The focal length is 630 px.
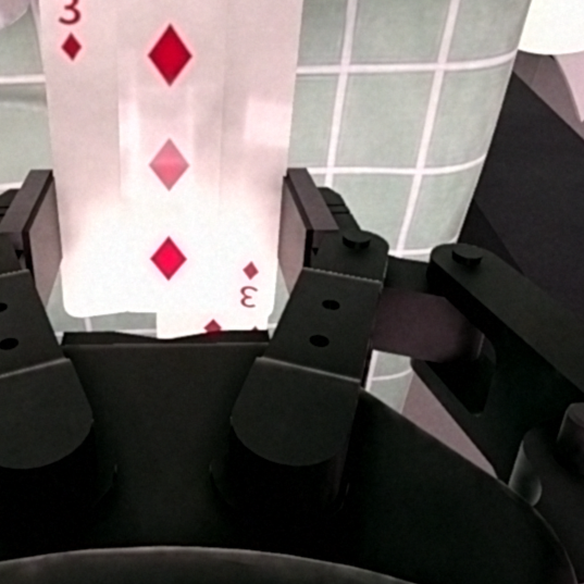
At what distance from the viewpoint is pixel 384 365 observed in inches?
14.77

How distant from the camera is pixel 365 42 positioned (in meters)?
0.238

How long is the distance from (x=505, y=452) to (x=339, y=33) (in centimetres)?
17.6

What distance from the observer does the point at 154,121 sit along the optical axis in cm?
14.0

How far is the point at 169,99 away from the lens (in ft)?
0.452

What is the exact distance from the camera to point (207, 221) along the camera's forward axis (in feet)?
0.513

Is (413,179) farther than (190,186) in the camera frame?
Yes

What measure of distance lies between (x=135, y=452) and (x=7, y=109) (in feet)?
0.676

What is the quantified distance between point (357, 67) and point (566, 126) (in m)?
0.456

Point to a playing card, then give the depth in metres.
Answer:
[189, 77], 0.136 metres

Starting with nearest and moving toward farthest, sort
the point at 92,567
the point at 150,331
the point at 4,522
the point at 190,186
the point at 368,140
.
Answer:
the point at 92,567
the point at 4,522
the point at 190,186
the point at 368,140
the point at 150,331

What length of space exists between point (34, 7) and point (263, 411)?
200mm

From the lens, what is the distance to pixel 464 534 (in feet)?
0.231

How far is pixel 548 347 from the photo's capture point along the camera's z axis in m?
0.098

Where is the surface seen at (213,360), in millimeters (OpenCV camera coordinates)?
(-11, 9, 89)

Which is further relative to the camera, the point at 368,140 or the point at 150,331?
the point at 150,331

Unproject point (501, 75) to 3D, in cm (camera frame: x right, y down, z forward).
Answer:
(8.3, -8.8, 26.5)

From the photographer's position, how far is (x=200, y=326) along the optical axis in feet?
1.071
